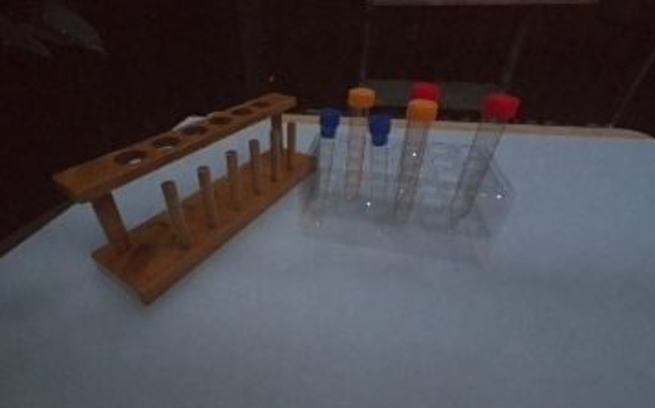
The 3D distance between the orange capped tube seen at (412, 141) and the clear plastic rack seen at (491, 214) comes to eight centimetres.
The estimated depth of point (359, 365) from the camera is nineteen centimetres.
The distance from the camera to the orange capped tube seen at (412, 141) is twenty-three centimetres.
The blue capped tube seen at (324, 143) lies at roughly twenty-two centimetres from the camera.
Measured in 3D, the distance from the red capped tube seen at (480, 143) to the brown wooden rack seen at (147, 275) is twenty-six centimetres.
